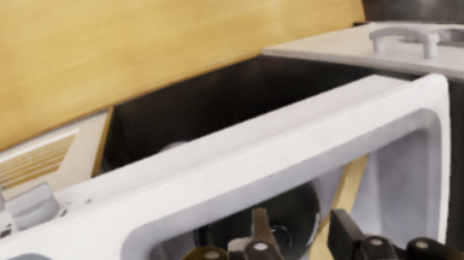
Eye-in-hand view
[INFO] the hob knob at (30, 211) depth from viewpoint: 20.5 cm
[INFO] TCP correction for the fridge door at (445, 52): right by 18.9 cm, then up by 10.8 cm
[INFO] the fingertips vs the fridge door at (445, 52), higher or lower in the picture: lower
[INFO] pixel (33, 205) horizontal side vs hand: left
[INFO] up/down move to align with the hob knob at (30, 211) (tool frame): down by 1.4 cm
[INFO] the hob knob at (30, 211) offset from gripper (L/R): left by 17.5 cm
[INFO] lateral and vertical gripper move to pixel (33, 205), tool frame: left by 17.7 cm, then down by 1.3 cm
